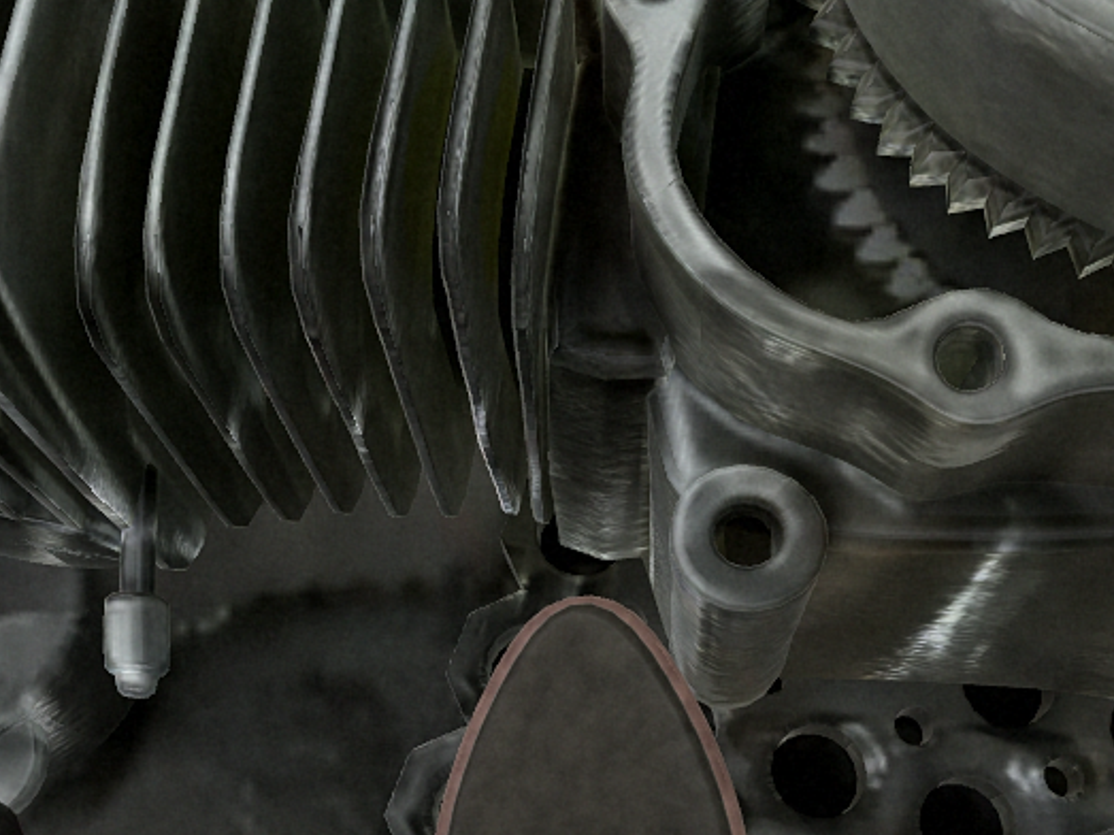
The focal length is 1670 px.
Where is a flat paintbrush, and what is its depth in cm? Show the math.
Pixel: (527, 791)
Edge pixels: (439, 820), (742, 820)
Size in the image = 742 - 439 = 303 px
Actual size: about 2.8 cm
Depth = focal length * actual size / size in the image = 1670 * 2.8 / 303 = 15.4 cm
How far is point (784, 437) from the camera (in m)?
0.241
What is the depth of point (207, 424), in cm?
28.7
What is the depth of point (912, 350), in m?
0.204
